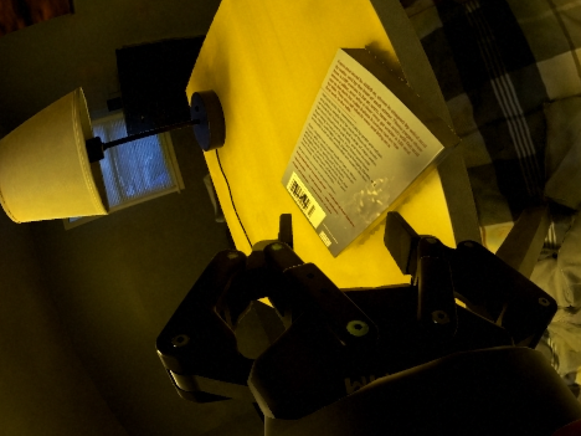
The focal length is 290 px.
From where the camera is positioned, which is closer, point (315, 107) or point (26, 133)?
point (315, 107)

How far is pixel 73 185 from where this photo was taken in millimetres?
323

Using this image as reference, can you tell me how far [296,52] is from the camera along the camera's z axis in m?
0.263

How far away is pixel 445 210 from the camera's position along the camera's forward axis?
190 mm

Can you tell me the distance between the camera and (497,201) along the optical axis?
49.1 cm

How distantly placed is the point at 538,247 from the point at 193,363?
50.4 centimetres

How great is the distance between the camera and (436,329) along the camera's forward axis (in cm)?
6.7

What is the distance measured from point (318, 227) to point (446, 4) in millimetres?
560

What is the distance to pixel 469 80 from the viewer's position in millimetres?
408

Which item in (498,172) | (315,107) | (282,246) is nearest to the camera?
(282,246)

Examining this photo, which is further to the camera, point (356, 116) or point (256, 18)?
point (256, 18)

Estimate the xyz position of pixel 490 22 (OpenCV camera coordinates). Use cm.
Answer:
(35.7, -35.2, 33.9)

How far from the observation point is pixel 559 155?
12.80 inches

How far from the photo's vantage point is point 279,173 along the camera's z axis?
0.376 m

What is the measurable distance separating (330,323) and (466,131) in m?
0.538

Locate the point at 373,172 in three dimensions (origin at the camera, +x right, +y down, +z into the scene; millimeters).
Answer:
(61, -34, 203)

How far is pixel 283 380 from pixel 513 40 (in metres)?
0.558

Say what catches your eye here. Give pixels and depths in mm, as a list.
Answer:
- book (380, 155): 192 mm
- table lamp (46, 173): 296 mm
